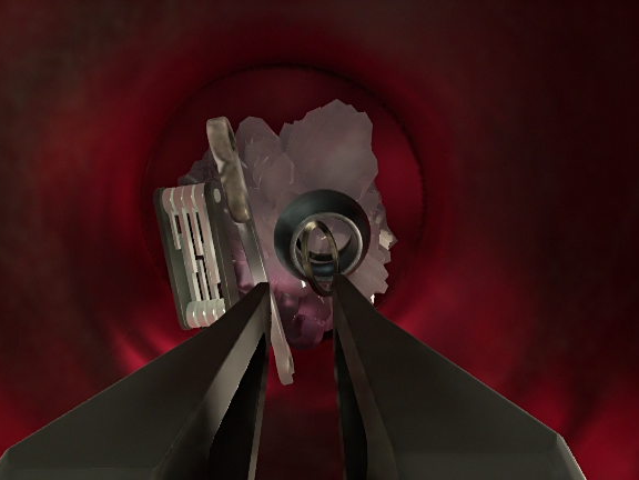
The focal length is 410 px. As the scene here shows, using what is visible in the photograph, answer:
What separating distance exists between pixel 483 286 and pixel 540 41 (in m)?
0.116

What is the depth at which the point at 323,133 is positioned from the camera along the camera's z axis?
7.75 inches

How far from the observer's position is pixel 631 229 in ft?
0.341

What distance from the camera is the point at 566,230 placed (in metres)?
0.129

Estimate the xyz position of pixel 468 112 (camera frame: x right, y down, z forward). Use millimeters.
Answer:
(54, -46, 147)

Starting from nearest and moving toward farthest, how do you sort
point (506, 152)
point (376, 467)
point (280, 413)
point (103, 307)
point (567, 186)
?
point (376, 467)
point (567, 186)
point (506, 152)
point (103, 307)
point (280, 413)

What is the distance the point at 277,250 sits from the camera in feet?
0.613

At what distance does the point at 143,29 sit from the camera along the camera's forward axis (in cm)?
11.6

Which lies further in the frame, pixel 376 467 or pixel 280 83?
pixel 280 83

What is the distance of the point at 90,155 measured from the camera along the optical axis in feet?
0.521

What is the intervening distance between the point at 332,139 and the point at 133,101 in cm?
8.7

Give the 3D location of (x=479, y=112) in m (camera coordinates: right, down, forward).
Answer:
(0.055, -0.043, 0.140)

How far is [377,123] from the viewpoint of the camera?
0.746ft

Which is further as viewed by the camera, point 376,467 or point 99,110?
point 99,110

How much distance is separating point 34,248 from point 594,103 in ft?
0.560

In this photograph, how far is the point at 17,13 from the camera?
7.7 cm

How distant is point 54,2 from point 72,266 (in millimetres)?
113

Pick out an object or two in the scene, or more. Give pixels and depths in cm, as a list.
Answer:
- black tapered ring (284, 233): 18.1 cm
- small metal lever (229, 148): 17.3 cm
- thin spacer ring (315, 290): 16.6 cm
